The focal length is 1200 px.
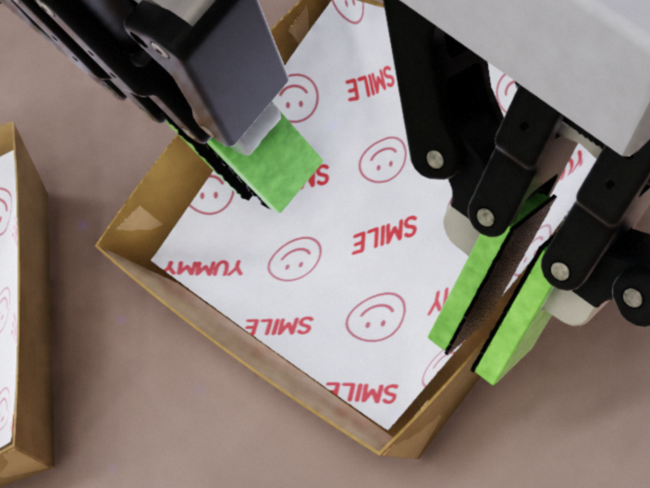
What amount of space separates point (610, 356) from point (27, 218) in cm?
22.3

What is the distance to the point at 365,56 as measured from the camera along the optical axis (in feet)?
1.410

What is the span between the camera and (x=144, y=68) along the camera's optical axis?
0.339 m

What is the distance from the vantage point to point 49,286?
0.464 m

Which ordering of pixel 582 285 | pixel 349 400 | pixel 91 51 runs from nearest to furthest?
pixel 582 285, pixel 91 51, pixel 349 400

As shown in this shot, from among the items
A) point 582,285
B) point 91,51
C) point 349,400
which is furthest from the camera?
point 349,400

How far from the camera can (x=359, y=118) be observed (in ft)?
1.411

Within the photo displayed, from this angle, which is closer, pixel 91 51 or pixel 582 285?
pixel 582 285

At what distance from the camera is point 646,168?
26.2cm

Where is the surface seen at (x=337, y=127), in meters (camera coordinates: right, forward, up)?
(0.004, 0.430, 0.042)

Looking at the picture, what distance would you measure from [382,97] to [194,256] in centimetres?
8.7

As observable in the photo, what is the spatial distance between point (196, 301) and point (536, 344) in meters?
0.123

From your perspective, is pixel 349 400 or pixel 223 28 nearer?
pixel 223 28

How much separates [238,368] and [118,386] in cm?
4.7

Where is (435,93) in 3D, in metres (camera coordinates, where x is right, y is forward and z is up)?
(0.027, 0.291, 0.036)

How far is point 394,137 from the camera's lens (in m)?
0.424

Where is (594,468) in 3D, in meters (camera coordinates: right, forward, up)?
(0.078, 0.341, -0.064)

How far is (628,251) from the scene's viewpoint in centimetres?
28.7

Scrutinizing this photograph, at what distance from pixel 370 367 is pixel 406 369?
0.040 feet

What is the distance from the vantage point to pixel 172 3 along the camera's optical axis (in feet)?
0.968

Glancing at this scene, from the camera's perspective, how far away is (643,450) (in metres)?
0.338

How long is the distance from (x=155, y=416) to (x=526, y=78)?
0.899 ft
